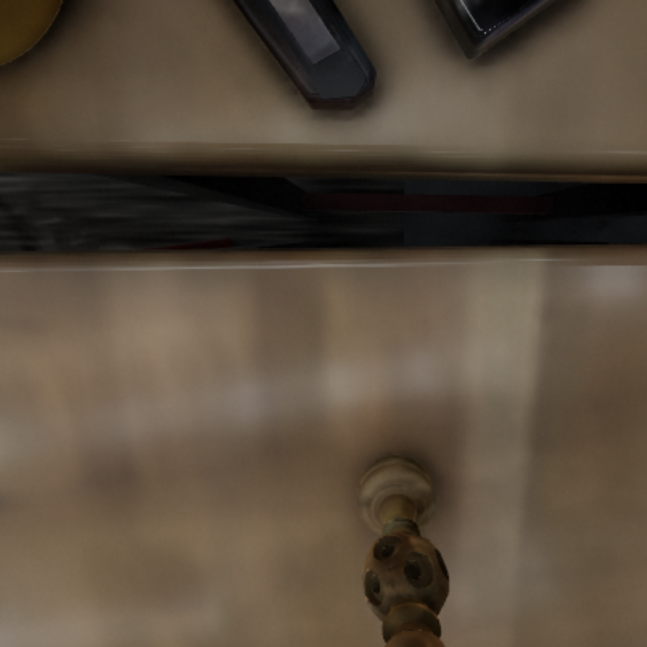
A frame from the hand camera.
farther object (the point at (634, 346) | the point at (39, 293)) ... The point at (39, 293)
farther object (the point at (399, 87) | the point at (242, 519)) ... The point at (242, 519)
farther object (the point at (195, 416) | the point at (488, 113)) ... The point at (195, 416)
depth to the point at (94, 100) ... 148 mm
